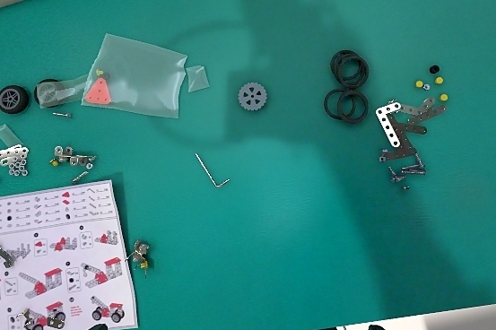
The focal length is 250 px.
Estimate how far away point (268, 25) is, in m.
0.32
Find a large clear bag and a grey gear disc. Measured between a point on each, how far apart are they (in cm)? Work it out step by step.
Large clear bag: at (129, 78), depth ≈ 31.3 cm
Grey gear disc: at (241, 92), depth ≈ 30.5 cm
Gap in the image plane ≈ 14.0 cm
Depth gap = 31.3 − 30.5 = 0.8 cm
Total distance = √(gap in the image plane² + depth gap²) = √(14.0² + 0.8²) = 14.0 cm
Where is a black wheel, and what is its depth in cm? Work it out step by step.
Position in the image: (5, 105)
Opposite edges: (13, 85), (13, 113)
Size in the image = 113 − 85 = 28 px
Physical size ≈ 3.5 cm
Distance = focal length × physical size / size in the image = 250 × 3.5 / 28 = 31.2 cm
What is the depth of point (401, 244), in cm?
28.4
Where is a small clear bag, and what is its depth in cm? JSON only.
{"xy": [195, 80], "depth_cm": 31.0}
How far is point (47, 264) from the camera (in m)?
0.29
